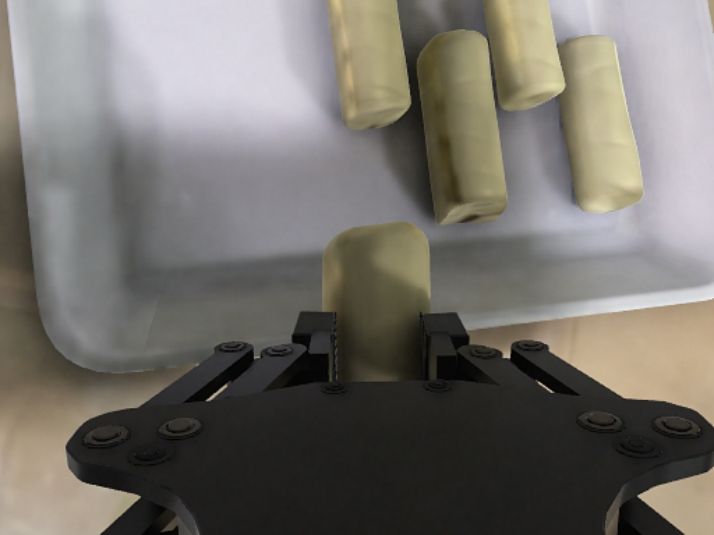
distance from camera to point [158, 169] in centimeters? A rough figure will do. 24 cm
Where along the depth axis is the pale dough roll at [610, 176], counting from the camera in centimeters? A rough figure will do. 27 cm
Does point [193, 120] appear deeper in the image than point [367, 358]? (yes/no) Yes
